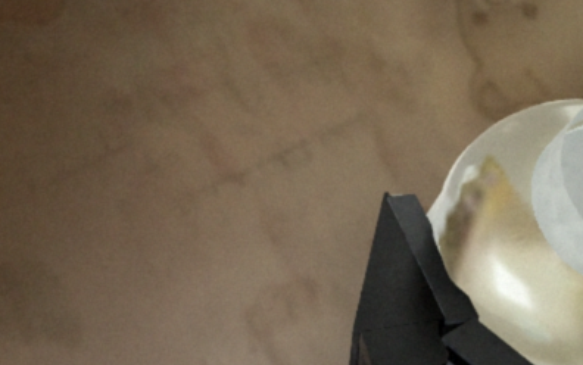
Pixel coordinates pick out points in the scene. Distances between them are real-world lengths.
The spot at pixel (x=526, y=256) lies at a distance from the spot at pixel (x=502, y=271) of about 5 millimetres.
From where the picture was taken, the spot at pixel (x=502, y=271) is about 180 millimetres away.
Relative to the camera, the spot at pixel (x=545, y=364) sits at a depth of 190 millimetres.
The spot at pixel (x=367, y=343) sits 178 millimetres from the camera.
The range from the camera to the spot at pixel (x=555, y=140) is 176 millimetres.
